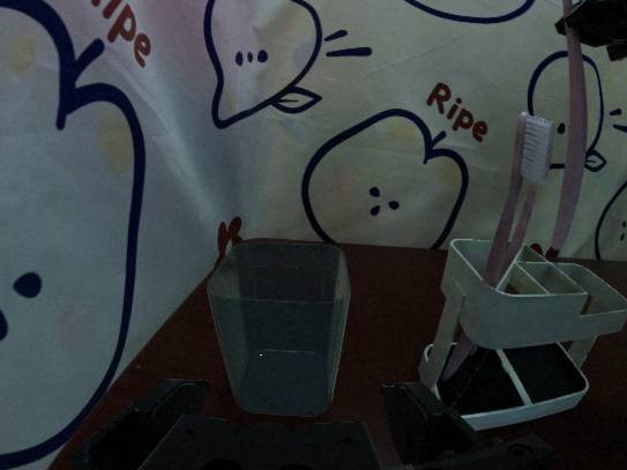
Could you work out the distance between the spot at pixel [380, 269] and the translucent cup at [299, 303]? Answer: 27.8 cm
Could you work out the distance between the spot at pixel [572, 398] and the white toothbrush holder at [535, 364]? Answer: 5.2 cm
Could you work out the distance between the spot at pixel [158, 367] and the spot at pixel [403, 411]? Answer: 20.2 cm
Could you work out the distance between the spot at pixel [485, 248] and the spot at pixel [355, 360]? Answer: 13.7 cm
How far does the white toothbrush holder at [535, 364] lie from the point of view of this shot? Answer: 18.5 cm
From the viewpoint of this shot, is the translucent cup at [299, 303] under 30 cm away? Answer: yes
How far away does the spot at pixel [380, 269] sit from the point where this was shot? Answer: 39.0 cm
